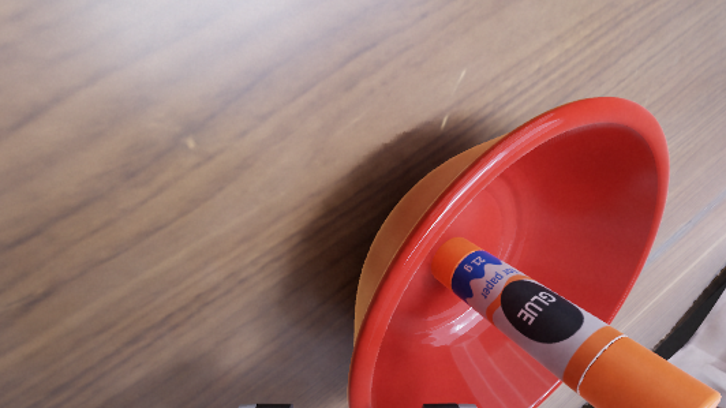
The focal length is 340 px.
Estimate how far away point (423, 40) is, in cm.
11.8
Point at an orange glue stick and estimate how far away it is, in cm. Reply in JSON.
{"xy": [573, 332], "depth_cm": 11.3}
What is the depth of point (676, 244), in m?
0.344
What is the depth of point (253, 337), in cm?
13.8
